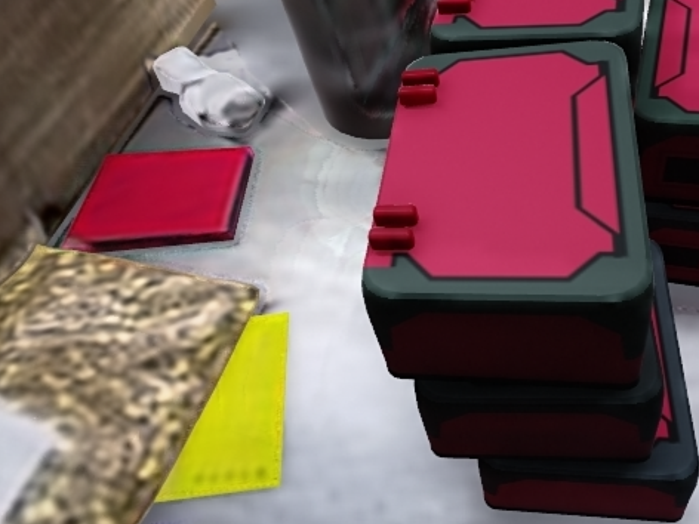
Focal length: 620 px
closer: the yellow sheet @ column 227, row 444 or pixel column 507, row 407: pixel column 507, row 407
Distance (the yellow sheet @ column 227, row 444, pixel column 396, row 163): 17.0 cm
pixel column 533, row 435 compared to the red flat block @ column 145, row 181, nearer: pixel column 533, row 435
